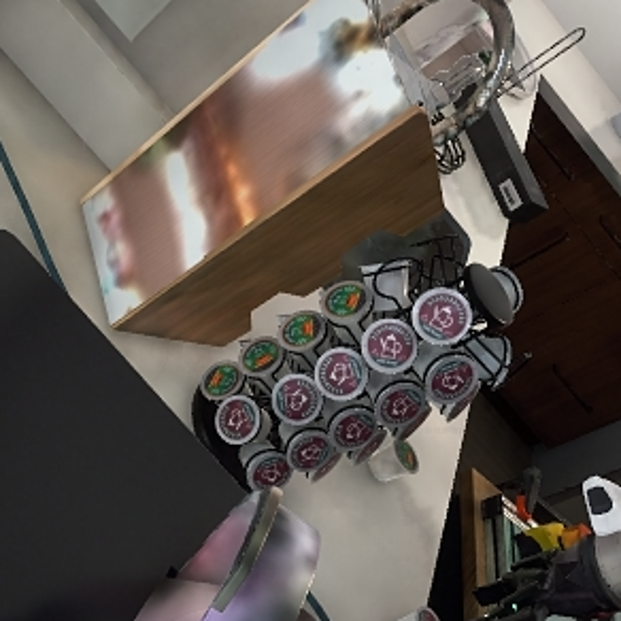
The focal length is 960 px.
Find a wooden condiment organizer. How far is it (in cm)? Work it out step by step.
Location: (215, 235)
Edges: (204, 92), (323, 285)
Span in pixels = sqrt((323 - 204)^2 + (285 - 92)^2) = 227 px
Real span: about 24.2 cm
Depth = focal length * real span / span in pixels = 960 * 24.2 / 227 = 102.3 cm
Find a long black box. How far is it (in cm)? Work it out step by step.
Location: (515, 192)
Edges: (484, 173), (523, 155)
Span in pixels = sqrt((523 - 484)^2 + (173 - 155)^2) = 43 px
Real span: about 9.8 cm
Depth = focal length * real span / span in pixels = 960 * 9.8 / 43 = 218.8 cm
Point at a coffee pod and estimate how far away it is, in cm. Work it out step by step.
Location: (354, 437)
Edges: (330, 429), (378, 429)
Span in pixels = 378 - 330 = 48 px
Real span: about 4.9 cm
Depth = focal length * real span / span in pixels = 960 * 4.9 / 48 = 98.0 cm
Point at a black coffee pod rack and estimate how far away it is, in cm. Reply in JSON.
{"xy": [485, 290], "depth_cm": 87.4}
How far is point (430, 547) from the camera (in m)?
1.245
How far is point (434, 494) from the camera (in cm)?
131.3
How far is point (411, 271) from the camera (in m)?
1.926
